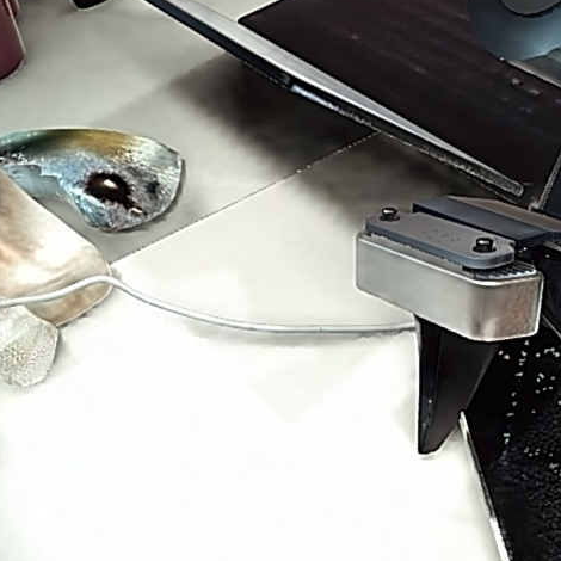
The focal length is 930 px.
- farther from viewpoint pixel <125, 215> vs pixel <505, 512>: pixel <125, 215>
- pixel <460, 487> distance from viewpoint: 41 cm
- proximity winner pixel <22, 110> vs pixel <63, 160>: pixel <63, 160>
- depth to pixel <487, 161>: 56 cm
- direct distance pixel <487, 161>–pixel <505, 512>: 24 cm
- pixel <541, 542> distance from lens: 37 cm
